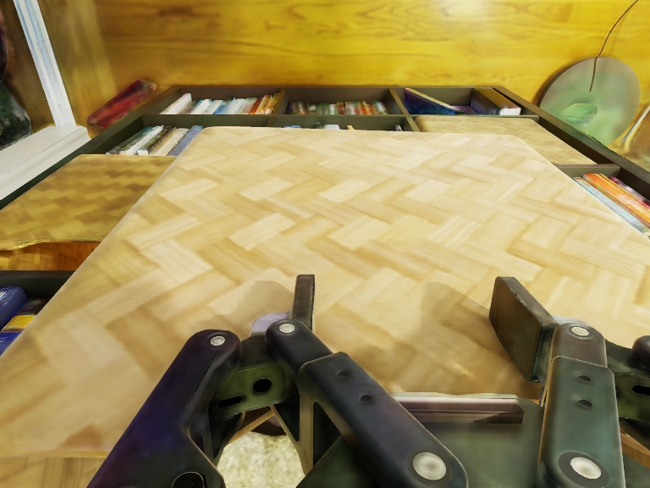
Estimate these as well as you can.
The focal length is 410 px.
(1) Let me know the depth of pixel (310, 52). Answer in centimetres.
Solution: That's 135.5 cm.
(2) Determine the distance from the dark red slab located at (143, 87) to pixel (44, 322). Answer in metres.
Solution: Best guess: 1.417 m.
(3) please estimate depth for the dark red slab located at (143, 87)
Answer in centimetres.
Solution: 137.0 cm.
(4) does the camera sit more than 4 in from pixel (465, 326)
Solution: yes
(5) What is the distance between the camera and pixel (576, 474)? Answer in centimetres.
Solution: Its depth is about 6.7 cm.
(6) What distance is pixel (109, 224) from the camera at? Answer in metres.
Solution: It's roughly 0.550 m from the lens.
